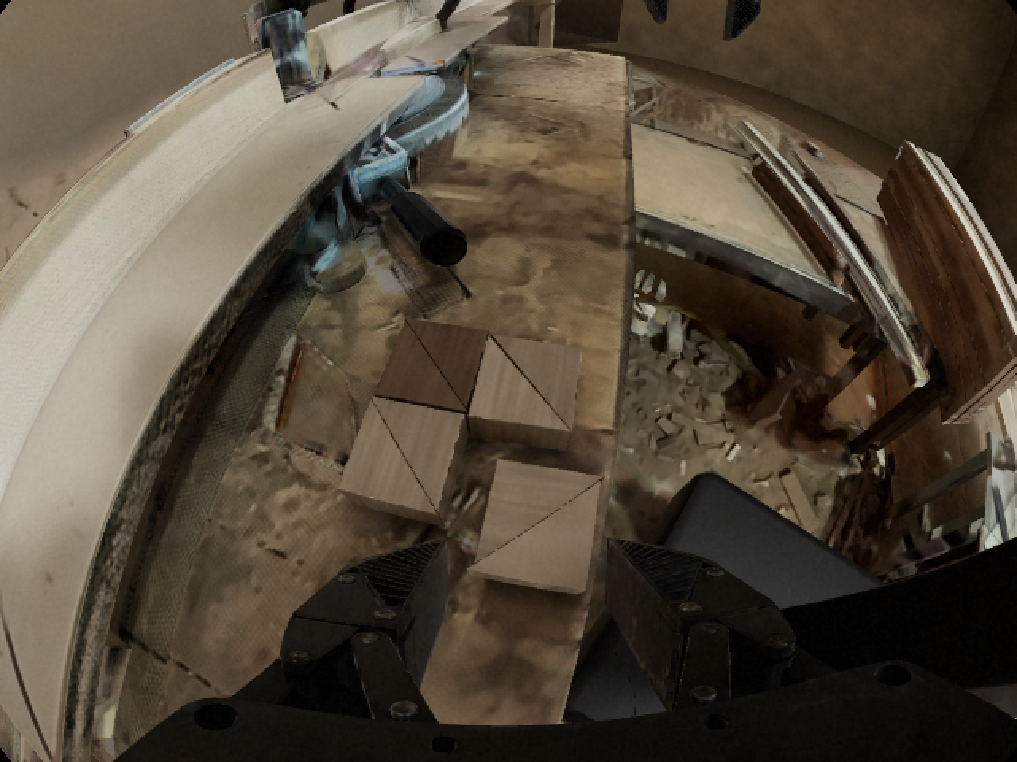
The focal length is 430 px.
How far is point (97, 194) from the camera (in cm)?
16.0
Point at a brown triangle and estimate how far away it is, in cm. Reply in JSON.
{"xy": [458, 343], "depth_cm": 23.0}
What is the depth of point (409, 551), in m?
0.128
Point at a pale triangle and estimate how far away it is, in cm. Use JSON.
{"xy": [506, 513], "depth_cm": 18.1}
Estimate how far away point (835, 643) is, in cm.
37.7
